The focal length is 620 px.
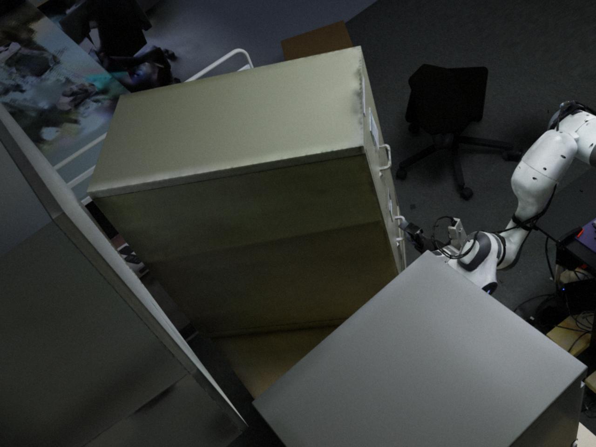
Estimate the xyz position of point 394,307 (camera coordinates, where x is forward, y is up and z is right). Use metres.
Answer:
(1.234, -0.165, 0.190)

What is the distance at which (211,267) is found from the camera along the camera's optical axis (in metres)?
1.82

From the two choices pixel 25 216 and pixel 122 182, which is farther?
pixel 122 182

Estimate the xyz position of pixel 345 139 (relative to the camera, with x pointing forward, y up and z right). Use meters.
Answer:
(1.439, 0.194, 0.110)

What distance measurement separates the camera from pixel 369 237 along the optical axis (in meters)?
1.67

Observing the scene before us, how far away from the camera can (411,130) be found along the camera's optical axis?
3.76m

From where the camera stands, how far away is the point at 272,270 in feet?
5.95

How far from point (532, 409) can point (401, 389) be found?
0.22 meters

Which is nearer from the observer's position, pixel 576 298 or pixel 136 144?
pixel 136 144

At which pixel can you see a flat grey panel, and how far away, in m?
(103, 263), 0.924 m

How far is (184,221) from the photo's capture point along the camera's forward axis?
1654 mm

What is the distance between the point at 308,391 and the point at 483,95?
7.879ft

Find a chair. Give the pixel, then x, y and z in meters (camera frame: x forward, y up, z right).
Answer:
(453, 103), at (3.020, 0.580, 0.751)

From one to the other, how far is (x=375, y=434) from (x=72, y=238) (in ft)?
1.99

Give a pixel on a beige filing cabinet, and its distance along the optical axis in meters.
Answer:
(205, 207), 1.606 meters

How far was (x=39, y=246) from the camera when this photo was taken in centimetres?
84.5

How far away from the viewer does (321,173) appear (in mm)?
1487

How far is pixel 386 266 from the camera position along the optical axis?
69.73 inches

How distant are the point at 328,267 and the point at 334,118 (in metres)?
0.48

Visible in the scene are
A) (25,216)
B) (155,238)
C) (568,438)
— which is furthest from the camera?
(155,238)
